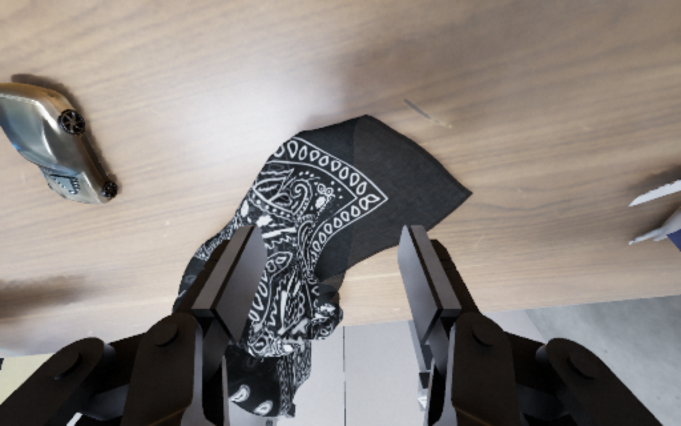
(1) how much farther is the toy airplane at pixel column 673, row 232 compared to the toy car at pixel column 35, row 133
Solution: Looks like 67 millimeters.
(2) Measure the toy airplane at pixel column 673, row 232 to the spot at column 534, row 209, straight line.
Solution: Roughly 126 millimeters.
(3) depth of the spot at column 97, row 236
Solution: That's 205 millimeters.
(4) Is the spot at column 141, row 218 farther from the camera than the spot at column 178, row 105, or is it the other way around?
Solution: Farther: the spot at column 141, row 218
